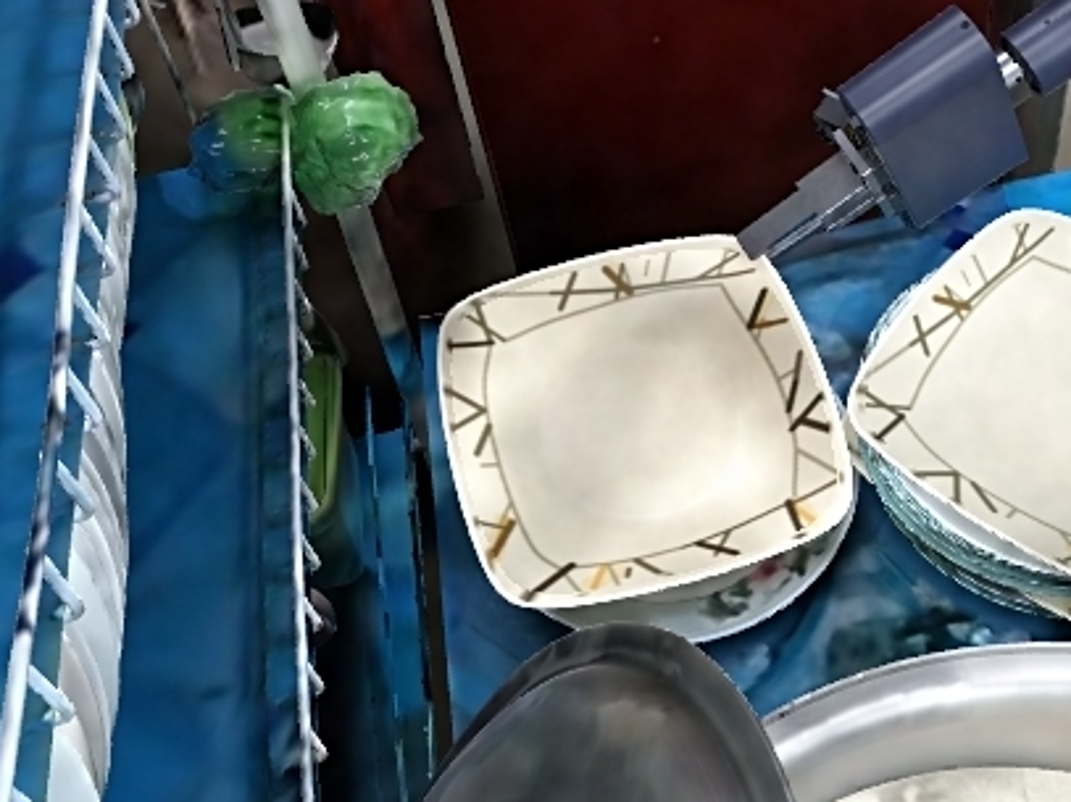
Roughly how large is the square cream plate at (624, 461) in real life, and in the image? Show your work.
Real size ~ 22.1 cm
Opposite edges: (450, 467), (824, 373)
Size in the image = sqrt((824 - 450)**2 + (467 - 373)**2) = 386 px
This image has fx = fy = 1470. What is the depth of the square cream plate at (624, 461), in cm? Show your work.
Depth = focal length * real size / size in the image = 1470 * 22.1 / 386 = 84.2 cm
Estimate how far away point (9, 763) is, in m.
0.324
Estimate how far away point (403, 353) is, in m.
1.026
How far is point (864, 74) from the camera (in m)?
0.834
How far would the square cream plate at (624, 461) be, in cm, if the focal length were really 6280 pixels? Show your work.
Depth = focal length * real size / size in the image = 6280 * 22.1 / 386 = 359.6 cm
